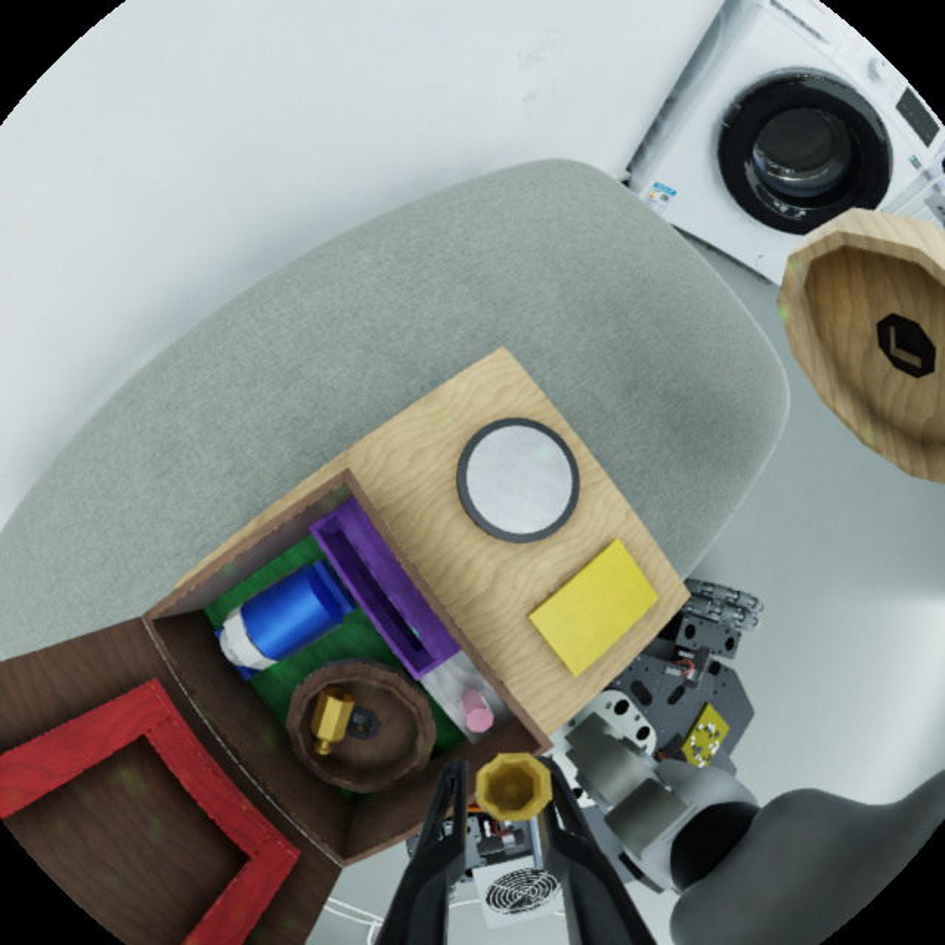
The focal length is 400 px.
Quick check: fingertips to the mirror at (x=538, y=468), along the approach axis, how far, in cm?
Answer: Around 16.0 cm forward.
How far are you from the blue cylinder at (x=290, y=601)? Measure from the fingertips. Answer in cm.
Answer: My estimate: 10.1 cm.
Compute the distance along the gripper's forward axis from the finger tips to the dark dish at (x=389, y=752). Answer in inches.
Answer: That'd be 2.3 in.
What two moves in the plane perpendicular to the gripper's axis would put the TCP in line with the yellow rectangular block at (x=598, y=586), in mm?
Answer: It's 64 mm right and 31 mm down in the gripper's frame.
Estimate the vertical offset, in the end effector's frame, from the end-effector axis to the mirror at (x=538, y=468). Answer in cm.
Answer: Shift 3.2 cm up.
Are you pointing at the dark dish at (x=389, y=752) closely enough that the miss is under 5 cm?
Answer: Nope
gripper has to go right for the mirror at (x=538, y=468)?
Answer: Yep
